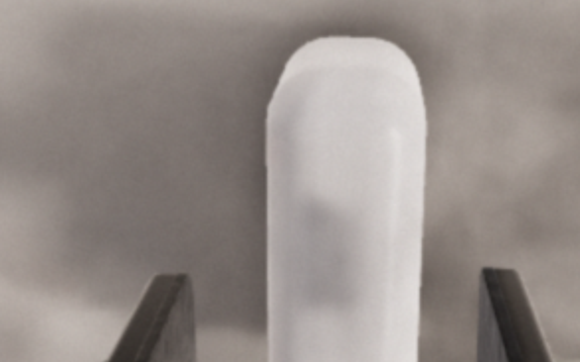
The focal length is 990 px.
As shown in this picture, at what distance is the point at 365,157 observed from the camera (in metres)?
0.18

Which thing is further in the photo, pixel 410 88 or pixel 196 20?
pixel 196 20

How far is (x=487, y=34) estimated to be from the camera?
220 millimetres

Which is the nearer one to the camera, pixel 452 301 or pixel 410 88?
pixel 410 88

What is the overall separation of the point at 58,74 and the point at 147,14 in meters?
0.03

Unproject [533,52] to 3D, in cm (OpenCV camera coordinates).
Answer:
(5.5, -2.9, 22.1)

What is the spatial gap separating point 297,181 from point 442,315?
79 mm

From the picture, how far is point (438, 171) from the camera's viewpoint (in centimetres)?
23.1

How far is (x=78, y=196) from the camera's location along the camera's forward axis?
0.24m

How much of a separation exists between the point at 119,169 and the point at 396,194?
0.271 feet

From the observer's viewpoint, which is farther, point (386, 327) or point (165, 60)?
point (165, 60)

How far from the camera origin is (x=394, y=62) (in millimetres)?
193

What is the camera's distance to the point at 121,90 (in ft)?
0.76

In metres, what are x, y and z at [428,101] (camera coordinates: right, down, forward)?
(0.032, -0.018, 0.226)

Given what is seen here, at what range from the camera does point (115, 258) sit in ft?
0.80

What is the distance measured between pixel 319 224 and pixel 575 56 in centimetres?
7.9

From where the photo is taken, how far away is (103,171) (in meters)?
0.24
